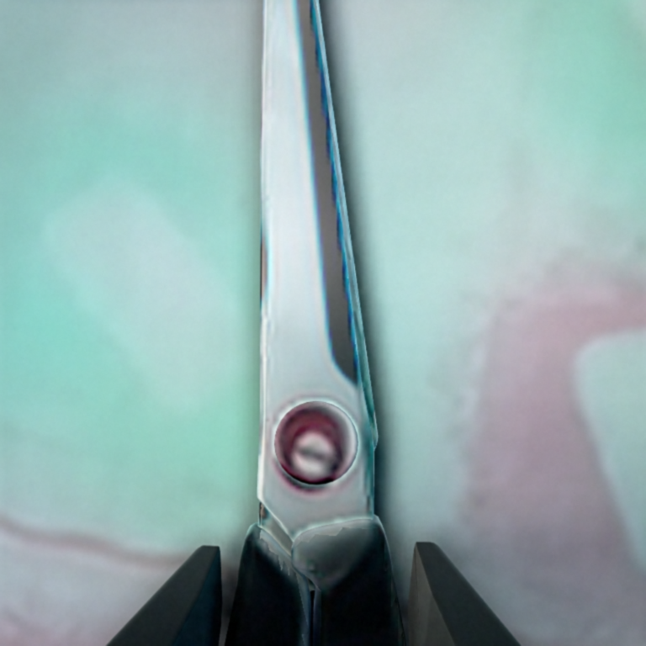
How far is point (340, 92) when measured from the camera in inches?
4.59

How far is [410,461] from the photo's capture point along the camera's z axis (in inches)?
4.57

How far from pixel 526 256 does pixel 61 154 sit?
7.7 cm

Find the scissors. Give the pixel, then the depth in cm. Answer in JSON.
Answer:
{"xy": [300, 361], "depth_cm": 10.7}

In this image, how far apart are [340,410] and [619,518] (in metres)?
0.049

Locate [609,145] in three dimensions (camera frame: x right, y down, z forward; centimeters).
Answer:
(4.6, -2.8, 11.6)

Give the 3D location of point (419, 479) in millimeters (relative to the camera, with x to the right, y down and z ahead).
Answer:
(15, 25, 116)

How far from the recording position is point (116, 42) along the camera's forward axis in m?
0.117

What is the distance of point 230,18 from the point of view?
117 mm

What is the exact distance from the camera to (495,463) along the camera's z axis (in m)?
0.116

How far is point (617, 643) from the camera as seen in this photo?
0.115m

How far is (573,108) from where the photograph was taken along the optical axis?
0.381 feet

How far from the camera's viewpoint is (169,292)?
117 millimetres
